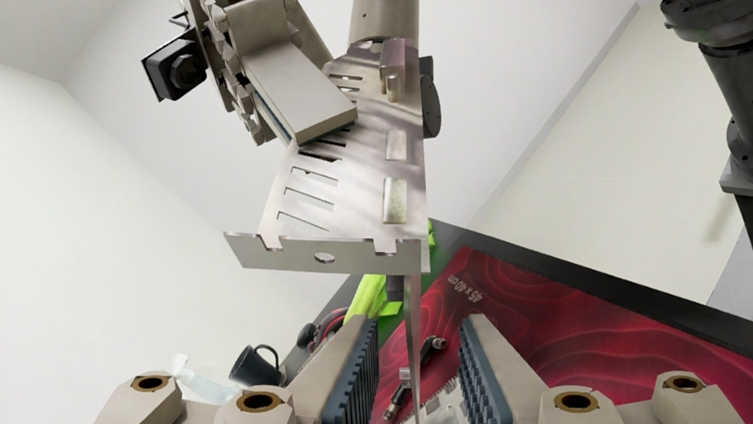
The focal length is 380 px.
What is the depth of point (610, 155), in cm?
167.4
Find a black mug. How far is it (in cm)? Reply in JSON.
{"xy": [249, 373], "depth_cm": 72.7}
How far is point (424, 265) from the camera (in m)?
0.084
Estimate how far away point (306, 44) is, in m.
0.349
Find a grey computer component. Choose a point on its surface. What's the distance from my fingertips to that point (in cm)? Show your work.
Where the fingertips would meet: at (418, 351), depth ≈ 10.4 cm
Grey computer component: at (397, 219), depth ≈ 9.0 cm
Forward = object depth - fingertip depth = 9.0 - 10.4 = -1.4 cm
Right of the fingertips ≈ -0.5 cm
Down from the fingertips ≈ -3.6 cm
Total distance = √(forward² + right² + down²) = √((-1.4)² + (-0.5)² + (-3.6)²) = 3.9 cm
